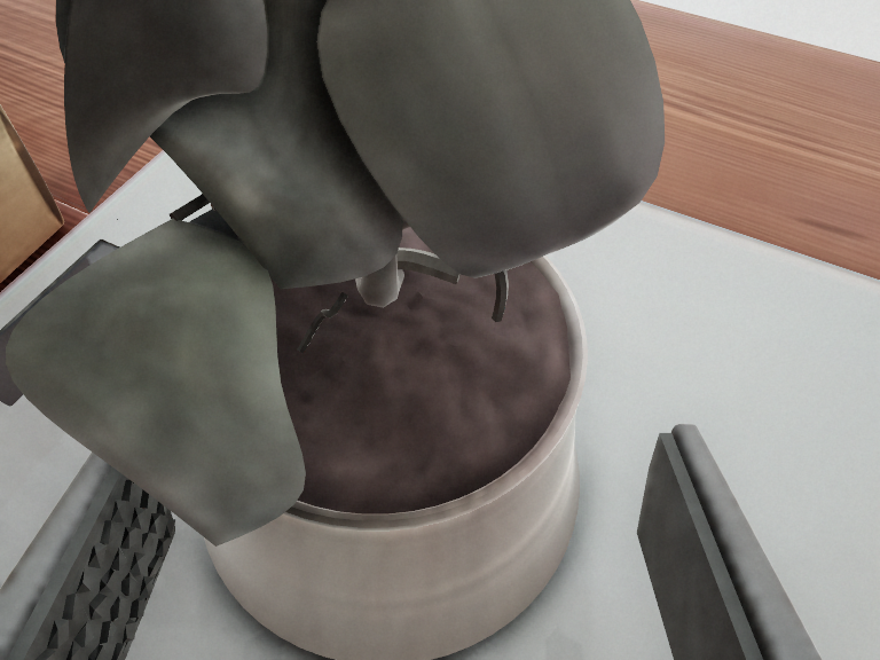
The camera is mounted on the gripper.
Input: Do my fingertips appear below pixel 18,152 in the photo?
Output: Yes.
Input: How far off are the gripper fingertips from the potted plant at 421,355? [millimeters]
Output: 24 millimeters.
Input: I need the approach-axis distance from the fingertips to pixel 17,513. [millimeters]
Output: 34 millimeters.
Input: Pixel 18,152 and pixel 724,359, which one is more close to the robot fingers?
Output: Pixel 724,359.
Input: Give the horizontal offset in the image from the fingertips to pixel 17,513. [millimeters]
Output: Left: 99 millimeters.
